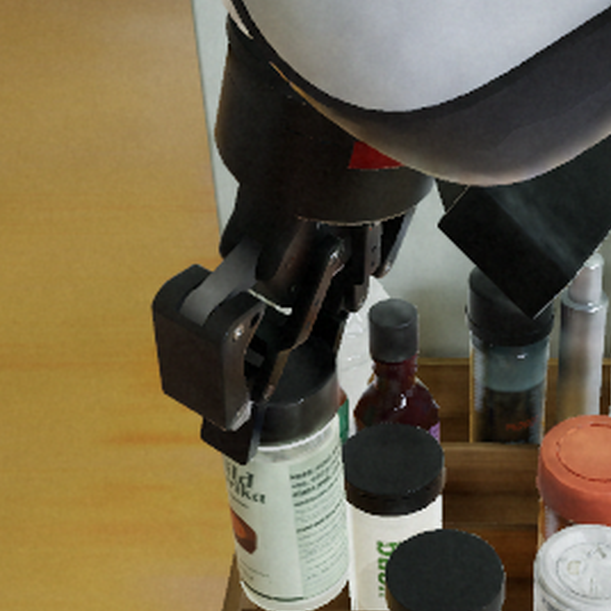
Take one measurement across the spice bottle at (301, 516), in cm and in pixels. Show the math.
Real span ≈ 4.5 cm
Edge pixels: (232, 526), (346, 510)
Span in the image = √((346 - 232)² + (526 - 510)²) = 115 px
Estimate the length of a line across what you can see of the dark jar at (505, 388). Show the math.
Real span ≈ 4.1 cm
Edge pixels: (469, 388), (544, 390)
Span in the image = √((544 - 469)² + (390 - 388)²) = 75 px
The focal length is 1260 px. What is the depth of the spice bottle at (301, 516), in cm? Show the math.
Depth = focal length × real span / span in the image = 1260 × 4.5 / 115 = 49.3 cm
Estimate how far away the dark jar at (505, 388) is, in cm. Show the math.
Depth = focal length × real span / span in the image = 1260 × 4.1 / 75 = 68.9 cm
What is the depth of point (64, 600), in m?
1.879
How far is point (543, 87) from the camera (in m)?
0.191
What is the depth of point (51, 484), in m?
2.093
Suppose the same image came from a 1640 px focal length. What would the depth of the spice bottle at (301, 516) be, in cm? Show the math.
Depth = focal length × real span / span in the image = 1640 × 4.5 / 115 = 64.2 cm
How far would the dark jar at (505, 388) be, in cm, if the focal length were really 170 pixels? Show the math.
Depth = focal length × real span / span in the image = 170 × 4.1 / 75 = 9.3 cm
